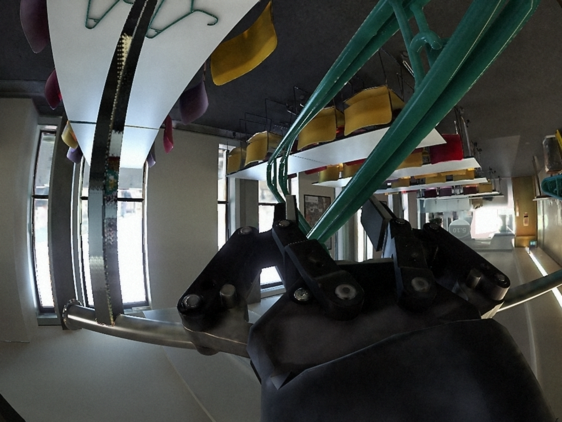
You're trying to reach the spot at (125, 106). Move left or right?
Left
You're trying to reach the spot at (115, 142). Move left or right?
Left
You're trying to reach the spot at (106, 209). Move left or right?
Left
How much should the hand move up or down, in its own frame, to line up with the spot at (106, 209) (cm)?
Down: 1.7 centimeters
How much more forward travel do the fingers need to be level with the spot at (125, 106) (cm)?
10.1 centimeters
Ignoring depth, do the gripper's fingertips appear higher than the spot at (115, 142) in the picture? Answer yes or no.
No
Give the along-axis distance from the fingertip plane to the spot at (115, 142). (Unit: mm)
71 millimeters
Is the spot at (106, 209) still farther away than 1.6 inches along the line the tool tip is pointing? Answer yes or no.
No
